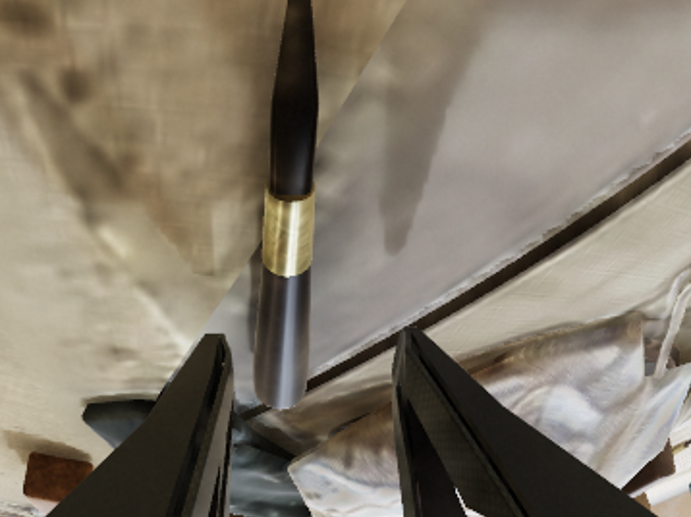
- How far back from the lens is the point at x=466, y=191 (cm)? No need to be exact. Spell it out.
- Nine centimetres
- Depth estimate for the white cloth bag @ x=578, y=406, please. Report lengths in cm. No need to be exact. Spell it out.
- Fourteen centimetres
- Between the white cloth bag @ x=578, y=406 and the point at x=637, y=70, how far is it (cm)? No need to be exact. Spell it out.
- Eleven centimetres
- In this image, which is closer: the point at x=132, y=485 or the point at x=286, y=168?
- The point at x=132, y=485
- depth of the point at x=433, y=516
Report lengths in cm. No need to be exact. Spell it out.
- Nine centimetres
